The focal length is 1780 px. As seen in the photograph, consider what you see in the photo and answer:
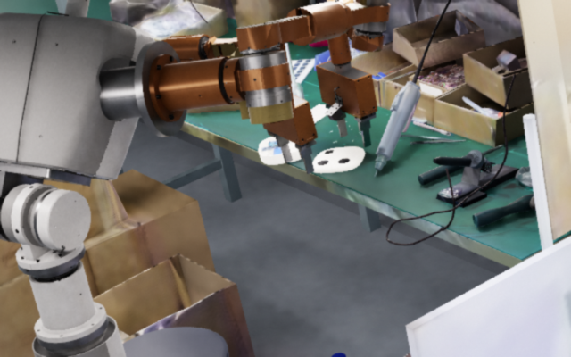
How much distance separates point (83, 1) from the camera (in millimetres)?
3214

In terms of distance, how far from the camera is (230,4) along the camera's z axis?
478.4 cm

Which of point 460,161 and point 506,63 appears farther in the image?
point 506,63

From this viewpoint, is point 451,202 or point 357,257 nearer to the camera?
point 451,202

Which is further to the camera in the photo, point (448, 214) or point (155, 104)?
point (448, 214)

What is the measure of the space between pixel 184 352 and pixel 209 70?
1003 mm

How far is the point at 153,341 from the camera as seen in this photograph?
391.9 centimetres

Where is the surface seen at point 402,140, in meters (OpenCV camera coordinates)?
(0.251, -0.081, 3.807)

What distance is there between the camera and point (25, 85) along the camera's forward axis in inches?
124.32

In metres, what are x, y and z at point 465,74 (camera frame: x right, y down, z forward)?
(0.388, -0.225, 3.845)

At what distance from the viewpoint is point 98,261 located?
4.675m

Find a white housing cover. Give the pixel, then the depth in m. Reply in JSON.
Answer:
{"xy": [343, 155], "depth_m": 3.766}

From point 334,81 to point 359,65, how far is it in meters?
0.428

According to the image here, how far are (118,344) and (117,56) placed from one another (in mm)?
553

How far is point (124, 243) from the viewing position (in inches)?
185.24

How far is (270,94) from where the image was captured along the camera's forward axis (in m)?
2.977

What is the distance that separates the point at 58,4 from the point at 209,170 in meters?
0.748

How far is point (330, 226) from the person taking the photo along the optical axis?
17.347 feet
